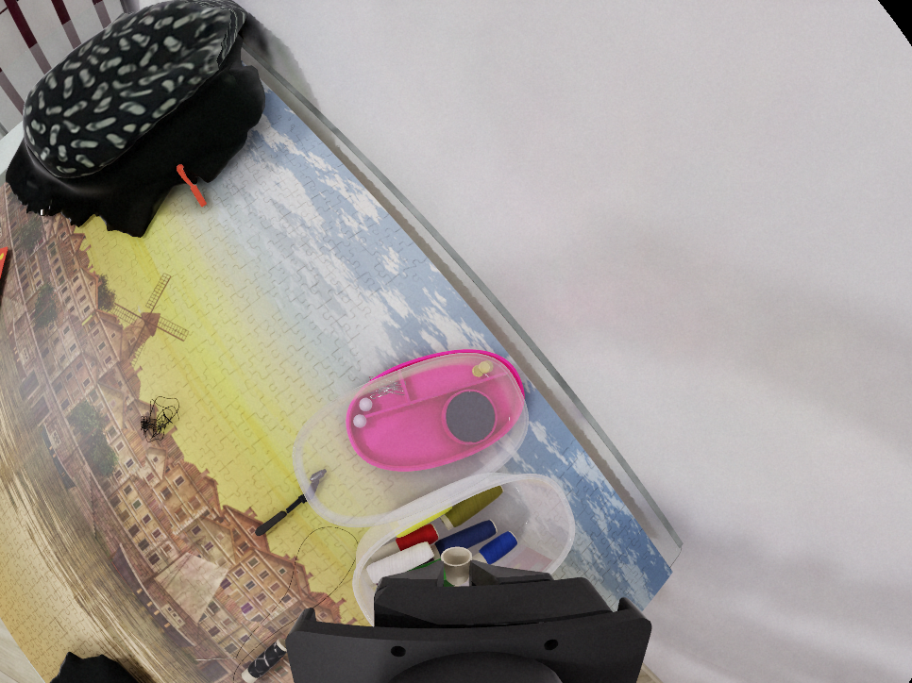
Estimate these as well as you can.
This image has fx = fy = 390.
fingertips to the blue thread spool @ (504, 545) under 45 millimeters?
no
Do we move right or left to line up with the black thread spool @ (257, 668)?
left
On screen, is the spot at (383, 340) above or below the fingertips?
above
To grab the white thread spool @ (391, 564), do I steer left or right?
left
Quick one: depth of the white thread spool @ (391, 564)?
about 242 millimeters
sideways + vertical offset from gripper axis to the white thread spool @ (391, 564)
left 41 millimeters; down 28 millimeters
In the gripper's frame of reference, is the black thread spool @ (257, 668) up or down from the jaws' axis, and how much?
down 125 millimeters
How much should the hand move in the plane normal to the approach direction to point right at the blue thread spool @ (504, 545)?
right 41 millimeters; down 27 millimeters
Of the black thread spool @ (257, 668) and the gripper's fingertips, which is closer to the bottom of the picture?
the black thread spool @ (257, 668)
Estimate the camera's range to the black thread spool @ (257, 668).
about 214 millimeters
